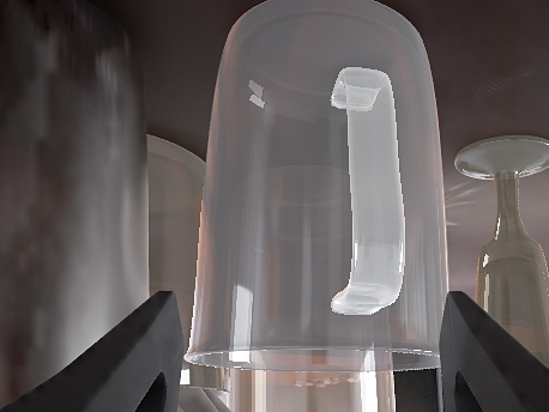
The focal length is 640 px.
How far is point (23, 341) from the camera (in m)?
0.130
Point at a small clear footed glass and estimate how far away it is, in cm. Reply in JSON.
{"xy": [522, 286], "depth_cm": 23.6}
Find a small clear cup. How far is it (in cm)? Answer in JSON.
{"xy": [325, 72], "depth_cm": 15.0}
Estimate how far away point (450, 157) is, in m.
0.269
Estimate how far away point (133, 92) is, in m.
0.172
